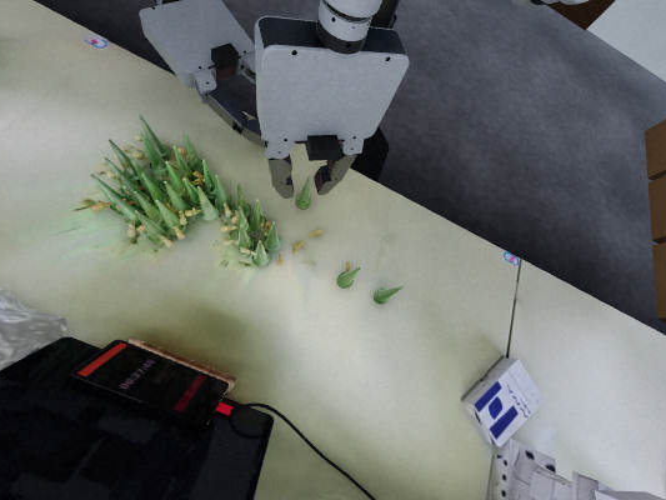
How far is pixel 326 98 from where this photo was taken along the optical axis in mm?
318

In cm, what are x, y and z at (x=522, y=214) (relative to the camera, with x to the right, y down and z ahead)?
(119.8, -22.7, 170.4)

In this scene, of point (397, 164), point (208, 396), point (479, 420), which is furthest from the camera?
point (397, 164)

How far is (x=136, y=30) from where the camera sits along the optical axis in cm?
150.5

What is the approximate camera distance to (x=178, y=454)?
30.6 cm

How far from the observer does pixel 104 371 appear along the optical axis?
345 millimetres

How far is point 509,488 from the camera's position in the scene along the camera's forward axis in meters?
0.457

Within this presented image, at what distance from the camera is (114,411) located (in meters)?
0.318

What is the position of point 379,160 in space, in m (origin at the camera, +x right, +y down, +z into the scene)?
(0.217, -0.404, 1.263)

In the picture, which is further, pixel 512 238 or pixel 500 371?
pixel 512 238

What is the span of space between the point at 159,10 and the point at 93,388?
0.597 metres

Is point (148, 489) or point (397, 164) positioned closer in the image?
point (148, 489)

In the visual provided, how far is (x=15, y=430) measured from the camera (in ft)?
0.886

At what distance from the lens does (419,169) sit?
163.2cm

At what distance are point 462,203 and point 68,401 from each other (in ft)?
5.695

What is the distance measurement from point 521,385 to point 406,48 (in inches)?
86.49

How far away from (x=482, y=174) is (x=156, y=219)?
1812 mm

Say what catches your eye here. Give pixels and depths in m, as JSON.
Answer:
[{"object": "green cone", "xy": [221, 195], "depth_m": 0.496}, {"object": "phone", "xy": [156, 373], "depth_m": 0.373}, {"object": "white box", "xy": [509, 406], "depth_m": 0.502}]
